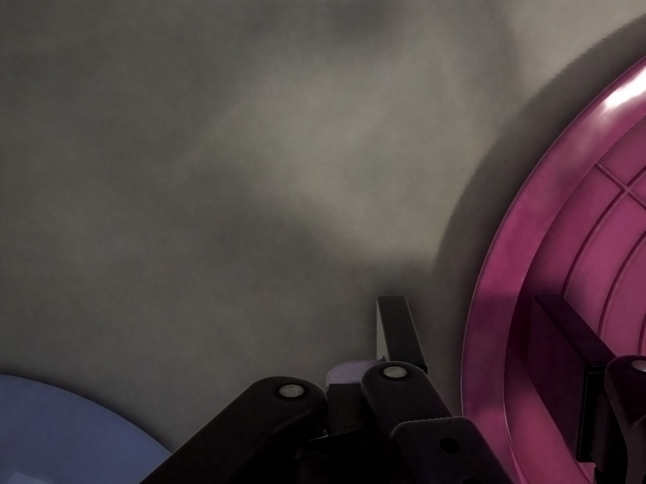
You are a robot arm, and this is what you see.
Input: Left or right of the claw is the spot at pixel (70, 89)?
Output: left
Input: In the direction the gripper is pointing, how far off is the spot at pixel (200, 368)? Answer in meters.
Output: about 0.009 m
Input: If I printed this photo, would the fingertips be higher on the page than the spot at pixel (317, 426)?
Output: yes
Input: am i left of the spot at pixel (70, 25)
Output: no
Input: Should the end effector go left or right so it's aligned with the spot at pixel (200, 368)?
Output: left
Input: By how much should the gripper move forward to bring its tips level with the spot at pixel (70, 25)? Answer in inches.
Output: about 0.5 in
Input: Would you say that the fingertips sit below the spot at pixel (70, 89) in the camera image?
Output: yes
